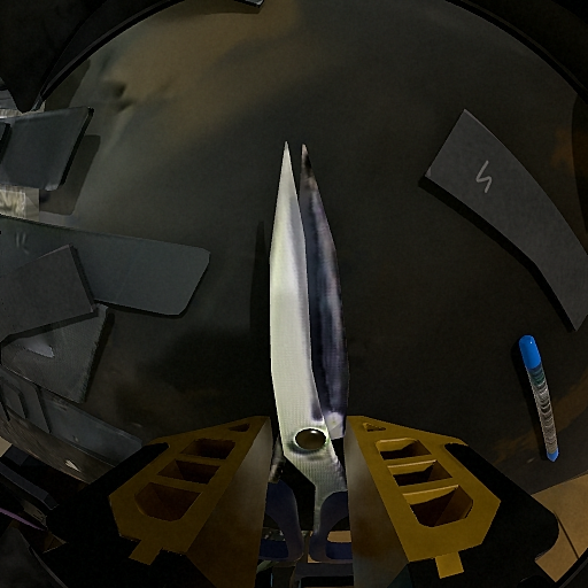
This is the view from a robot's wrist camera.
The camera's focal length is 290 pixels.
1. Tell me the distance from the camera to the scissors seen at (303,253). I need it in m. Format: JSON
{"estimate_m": 0.065}
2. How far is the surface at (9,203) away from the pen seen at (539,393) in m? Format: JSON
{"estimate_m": 0.257}
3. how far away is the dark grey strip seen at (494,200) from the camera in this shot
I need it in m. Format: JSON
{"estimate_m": 0.078}
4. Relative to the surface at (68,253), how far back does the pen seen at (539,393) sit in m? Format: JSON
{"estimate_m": 0.021}
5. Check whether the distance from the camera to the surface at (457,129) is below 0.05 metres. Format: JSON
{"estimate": false}
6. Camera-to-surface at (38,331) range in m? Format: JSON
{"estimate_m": 0.097}
